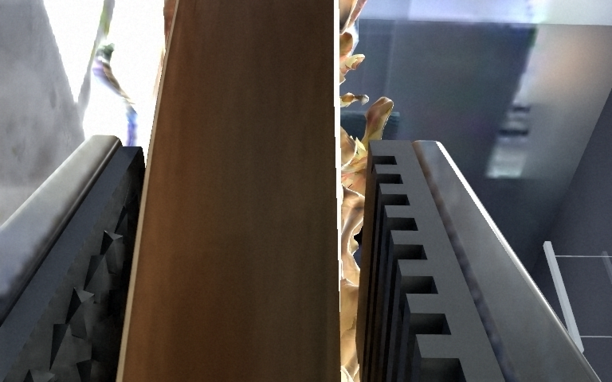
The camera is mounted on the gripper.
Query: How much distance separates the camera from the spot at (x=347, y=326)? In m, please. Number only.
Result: 0.638
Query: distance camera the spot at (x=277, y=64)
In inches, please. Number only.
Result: 2.6
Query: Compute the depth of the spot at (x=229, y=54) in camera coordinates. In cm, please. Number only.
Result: 6.7
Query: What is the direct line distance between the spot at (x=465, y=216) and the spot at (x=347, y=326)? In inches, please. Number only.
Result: 23.7
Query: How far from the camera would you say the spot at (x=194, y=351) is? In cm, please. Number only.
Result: 4.7
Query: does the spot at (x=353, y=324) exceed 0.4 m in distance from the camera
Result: yes
